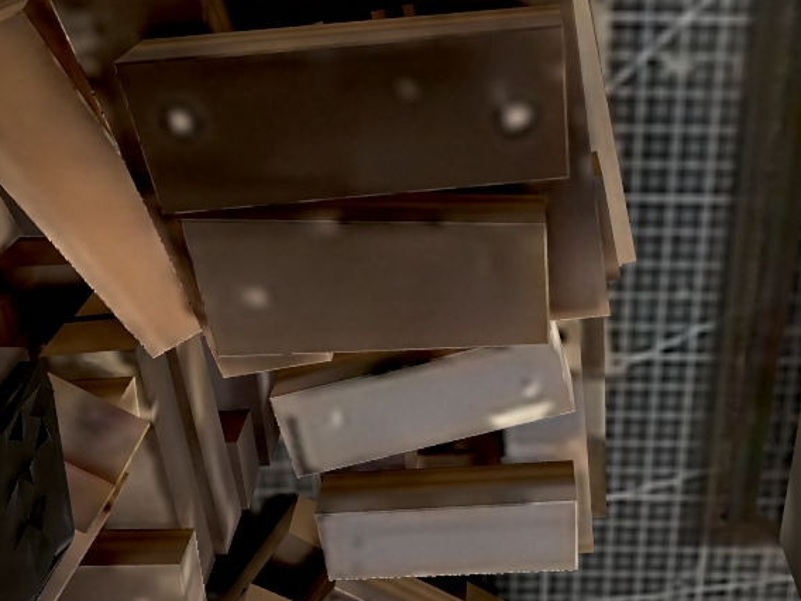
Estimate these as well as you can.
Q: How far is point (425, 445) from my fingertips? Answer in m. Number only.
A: 0.119
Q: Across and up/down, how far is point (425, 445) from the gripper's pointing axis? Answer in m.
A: 0.019 left / 0.067 down
